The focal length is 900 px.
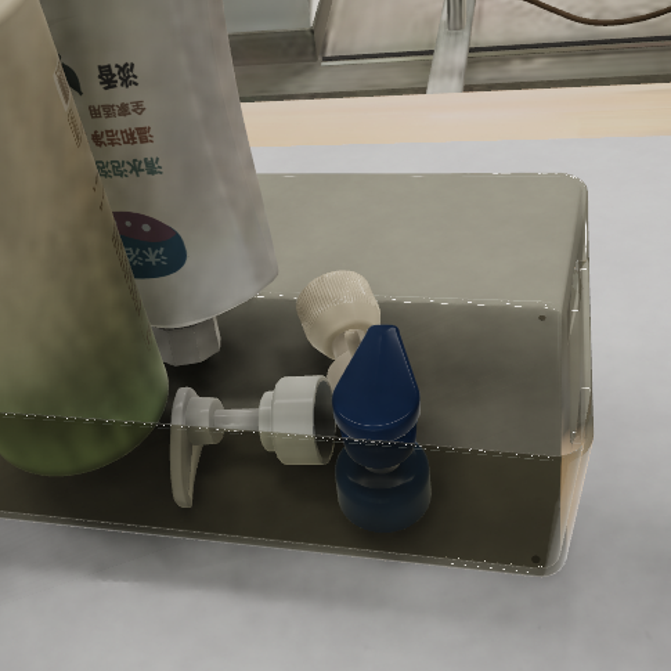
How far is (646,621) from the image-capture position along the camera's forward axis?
31.9 cm

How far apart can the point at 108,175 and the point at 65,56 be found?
0.047 m

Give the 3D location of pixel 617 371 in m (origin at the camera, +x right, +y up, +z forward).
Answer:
(0.122, -0.016, 0.402)

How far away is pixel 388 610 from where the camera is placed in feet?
1.083

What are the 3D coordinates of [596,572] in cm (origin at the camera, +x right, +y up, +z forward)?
(9.5, -8.7, 33.4)

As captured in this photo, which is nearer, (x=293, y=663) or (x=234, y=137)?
(x=293, y=663)

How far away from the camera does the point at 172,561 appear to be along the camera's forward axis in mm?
353

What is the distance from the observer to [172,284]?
381 millimetres

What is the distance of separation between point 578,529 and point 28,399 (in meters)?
0.211

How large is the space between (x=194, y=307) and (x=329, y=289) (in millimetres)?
60

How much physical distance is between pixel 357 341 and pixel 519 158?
0.220 meters

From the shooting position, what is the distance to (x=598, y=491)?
0.359 meters

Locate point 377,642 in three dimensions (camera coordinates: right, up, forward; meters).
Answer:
(0.015, -0.110, 0.322)

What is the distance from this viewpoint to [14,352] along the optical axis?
0.303 m

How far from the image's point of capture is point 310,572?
0.344m

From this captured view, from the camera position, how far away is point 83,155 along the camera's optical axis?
29.3cm

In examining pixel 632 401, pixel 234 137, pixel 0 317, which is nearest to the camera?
pixel 0 317

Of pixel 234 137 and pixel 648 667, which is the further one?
pixel 234 137

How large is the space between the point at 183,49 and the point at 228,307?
0.108m

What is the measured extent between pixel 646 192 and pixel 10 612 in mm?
371

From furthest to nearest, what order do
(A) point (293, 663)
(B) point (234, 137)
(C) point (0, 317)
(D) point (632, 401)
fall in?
(D) point (632, 401)
(B) point (234, 137)
(A) point (293, 663)
(C) point (0, 317)

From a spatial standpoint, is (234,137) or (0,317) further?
(234,137)

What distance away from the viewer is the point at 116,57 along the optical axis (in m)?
0.333
